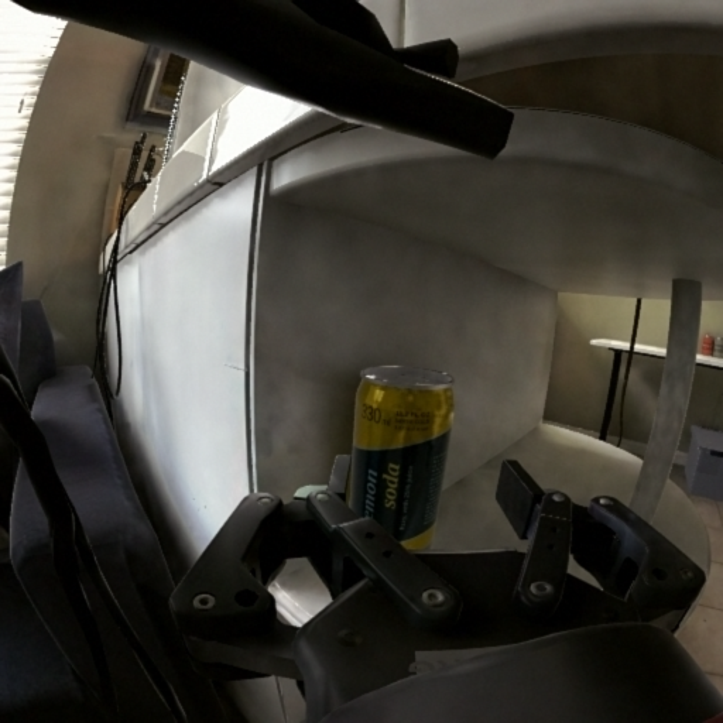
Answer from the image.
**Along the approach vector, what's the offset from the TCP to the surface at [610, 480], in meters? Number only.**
0.183

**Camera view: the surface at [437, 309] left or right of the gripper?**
right

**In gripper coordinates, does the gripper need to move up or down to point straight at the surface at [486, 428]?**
down

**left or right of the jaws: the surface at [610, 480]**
right

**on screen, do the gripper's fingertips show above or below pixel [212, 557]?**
above

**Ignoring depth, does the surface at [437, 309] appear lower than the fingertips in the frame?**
no

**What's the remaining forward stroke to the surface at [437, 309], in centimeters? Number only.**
13.7

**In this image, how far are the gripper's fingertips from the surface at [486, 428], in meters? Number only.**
0.266

